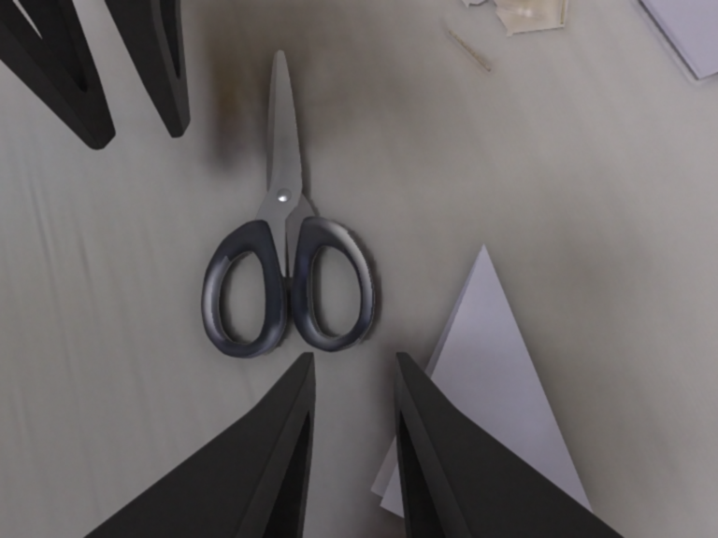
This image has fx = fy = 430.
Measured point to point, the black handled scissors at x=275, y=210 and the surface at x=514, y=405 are 4.5 in apart.
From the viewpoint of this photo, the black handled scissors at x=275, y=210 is 6.6 in away.
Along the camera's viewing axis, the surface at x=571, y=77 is 7.4 in out.
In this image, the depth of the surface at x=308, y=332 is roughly 6.1 in.
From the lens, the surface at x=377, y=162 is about 7.1 in away.
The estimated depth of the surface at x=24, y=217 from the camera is 6.8 in.
